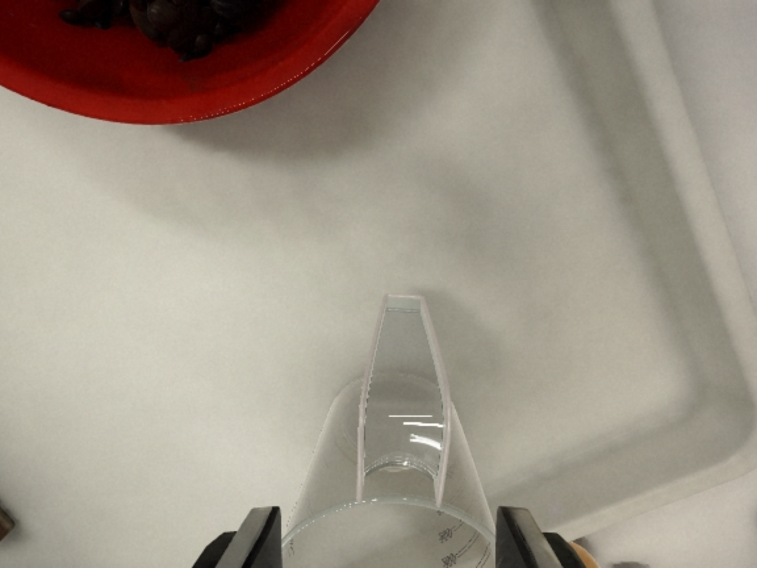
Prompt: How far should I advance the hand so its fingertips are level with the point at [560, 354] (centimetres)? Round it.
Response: 10 cm.

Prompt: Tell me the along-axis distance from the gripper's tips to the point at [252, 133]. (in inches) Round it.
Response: 3 in.

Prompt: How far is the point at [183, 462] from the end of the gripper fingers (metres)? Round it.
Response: 0.17 m.

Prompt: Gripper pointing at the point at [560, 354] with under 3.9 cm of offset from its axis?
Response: No.

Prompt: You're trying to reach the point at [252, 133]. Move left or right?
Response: Left.

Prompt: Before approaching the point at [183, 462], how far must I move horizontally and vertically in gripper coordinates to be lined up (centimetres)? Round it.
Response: Left: 11 cm / down: 4 cm.

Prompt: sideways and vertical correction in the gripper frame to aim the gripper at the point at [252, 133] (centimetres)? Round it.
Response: Left: 6 cm / up: 12 cm.

